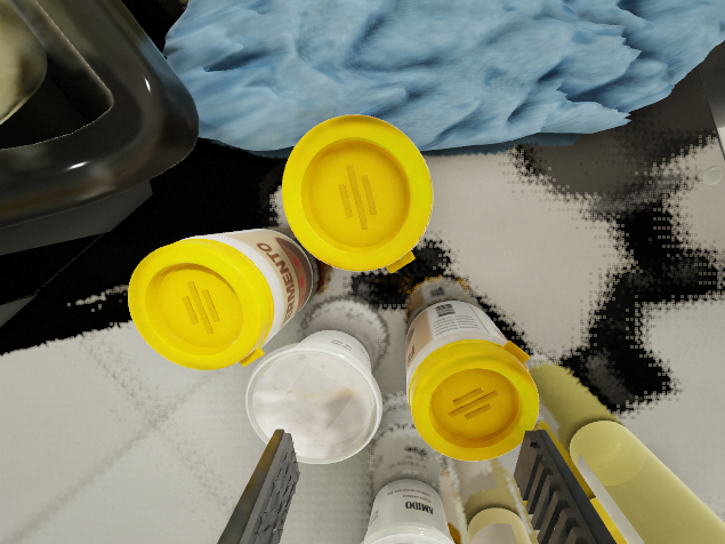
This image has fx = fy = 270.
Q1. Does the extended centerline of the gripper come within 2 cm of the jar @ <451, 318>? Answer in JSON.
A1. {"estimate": false}

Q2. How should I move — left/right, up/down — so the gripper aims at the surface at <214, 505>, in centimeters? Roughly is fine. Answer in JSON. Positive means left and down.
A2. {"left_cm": 15, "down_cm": 15}

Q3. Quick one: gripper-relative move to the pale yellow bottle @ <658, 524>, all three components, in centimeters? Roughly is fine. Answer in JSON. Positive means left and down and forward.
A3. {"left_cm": -12, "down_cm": 6, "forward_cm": 1}

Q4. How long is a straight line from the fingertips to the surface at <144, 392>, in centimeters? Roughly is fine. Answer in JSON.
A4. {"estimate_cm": 20}

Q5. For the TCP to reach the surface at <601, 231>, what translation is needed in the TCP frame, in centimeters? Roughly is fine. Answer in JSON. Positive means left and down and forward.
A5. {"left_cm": -11, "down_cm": -6, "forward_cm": 9}

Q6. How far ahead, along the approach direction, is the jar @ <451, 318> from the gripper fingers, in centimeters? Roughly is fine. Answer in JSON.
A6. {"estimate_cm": 5}

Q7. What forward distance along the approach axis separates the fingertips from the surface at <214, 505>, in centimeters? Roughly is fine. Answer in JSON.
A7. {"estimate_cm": 6}

